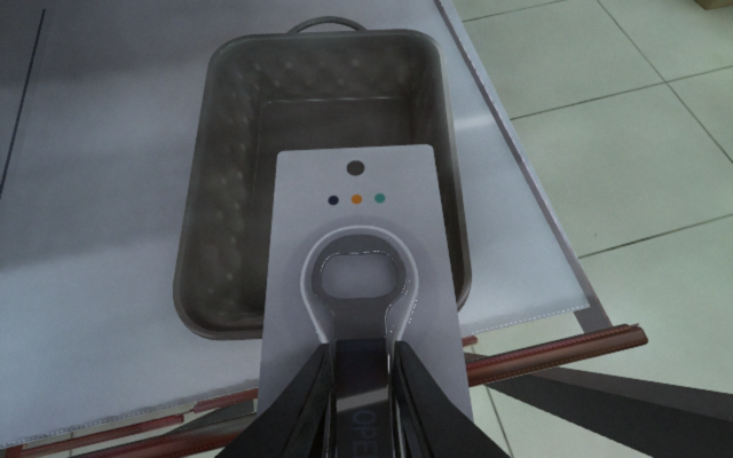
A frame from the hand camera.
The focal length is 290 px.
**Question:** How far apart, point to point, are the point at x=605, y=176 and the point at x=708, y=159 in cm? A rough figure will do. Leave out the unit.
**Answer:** 42

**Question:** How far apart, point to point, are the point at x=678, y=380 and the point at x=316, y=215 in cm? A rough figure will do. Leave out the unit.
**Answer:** 128

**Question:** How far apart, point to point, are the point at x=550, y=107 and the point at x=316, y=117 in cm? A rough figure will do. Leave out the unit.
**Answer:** 130

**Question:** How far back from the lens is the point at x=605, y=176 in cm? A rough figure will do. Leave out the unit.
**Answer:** 110

